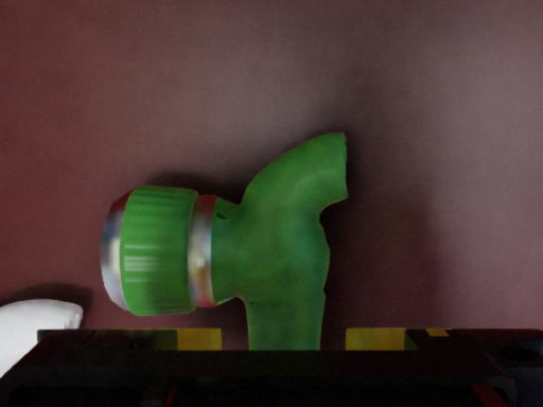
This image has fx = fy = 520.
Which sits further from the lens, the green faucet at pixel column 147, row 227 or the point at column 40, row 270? point at column 40, row 270
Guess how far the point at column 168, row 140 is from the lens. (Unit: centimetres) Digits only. 19
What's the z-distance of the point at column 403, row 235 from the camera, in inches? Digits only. 7
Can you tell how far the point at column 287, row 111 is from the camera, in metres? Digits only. 0.18
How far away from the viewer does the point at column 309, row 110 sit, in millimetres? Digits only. 175
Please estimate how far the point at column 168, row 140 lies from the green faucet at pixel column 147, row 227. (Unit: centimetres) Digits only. 5
